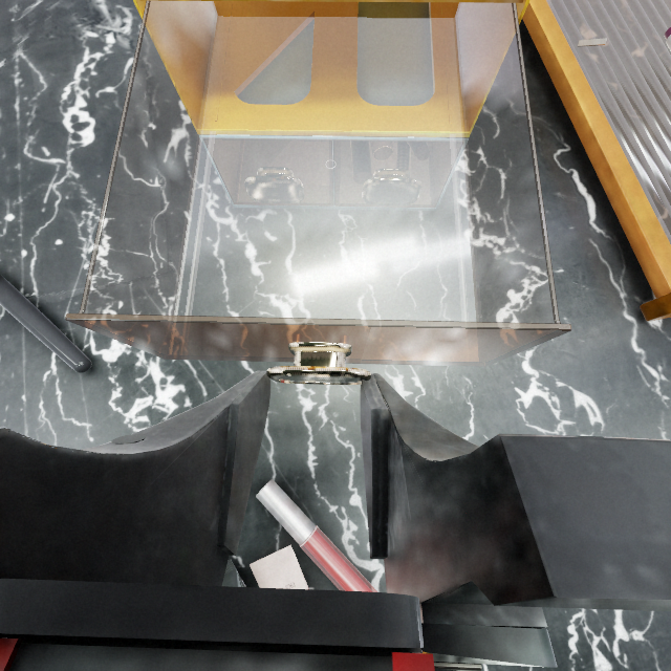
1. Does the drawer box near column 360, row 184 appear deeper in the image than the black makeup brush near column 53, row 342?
no
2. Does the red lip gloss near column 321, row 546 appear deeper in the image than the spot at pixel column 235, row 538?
yes
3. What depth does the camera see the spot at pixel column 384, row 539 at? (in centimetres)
10.7 cm
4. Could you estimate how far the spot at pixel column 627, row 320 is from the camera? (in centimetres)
26.1 cm
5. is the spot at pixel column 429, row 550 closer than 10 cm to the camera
yes
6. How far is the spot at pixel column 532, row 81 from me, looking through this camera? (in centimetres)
31.7 cm
